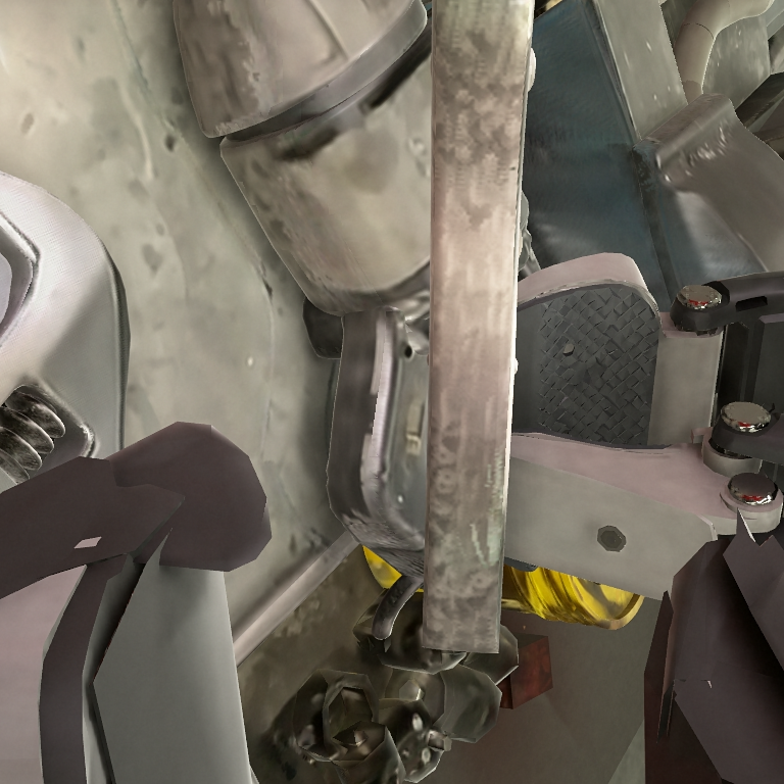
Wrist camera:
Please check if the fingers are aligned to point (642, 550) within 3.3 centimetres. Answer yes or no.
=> no
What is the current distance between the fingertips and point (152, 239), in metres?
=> The gap is 0.342 metres.
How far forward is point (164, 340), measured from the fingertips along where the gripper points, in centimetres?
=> Still 28.4 centimetres.
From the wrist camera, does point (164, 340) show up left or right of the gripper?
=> Left, judging by the image.
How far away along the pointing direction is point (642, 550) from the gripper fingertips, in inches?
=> Looks like 2.4 inches.
